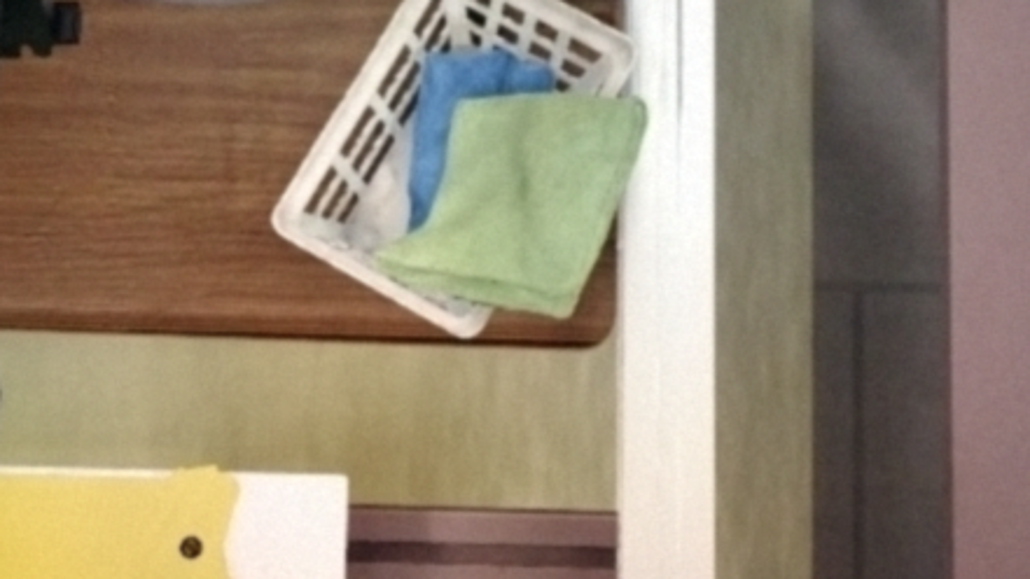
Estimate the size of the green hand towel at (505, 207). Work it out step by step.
Actual size ≈ 9.9 cm
Edge pixels: (468, 300), (551, 93)
Size in pixels = √((551 - 468)² + (300 - 93)²) = 223 px
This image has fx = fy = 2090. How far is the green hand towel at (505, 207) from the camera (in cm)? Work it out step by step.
Depth = focal length × actual size / size in pixels = 2090 × 9.9 / 223 = 92.8 cm
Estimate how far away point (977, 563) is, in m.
1.038
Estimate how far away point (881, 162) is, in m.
1.820
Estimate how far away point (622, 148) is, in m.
0.865
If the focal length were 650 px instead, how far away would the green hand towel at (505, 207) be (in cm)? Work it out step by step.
Depth = focal length × actual size / size in pixels = 650 × 9.9 / 223 = 28.9 cm
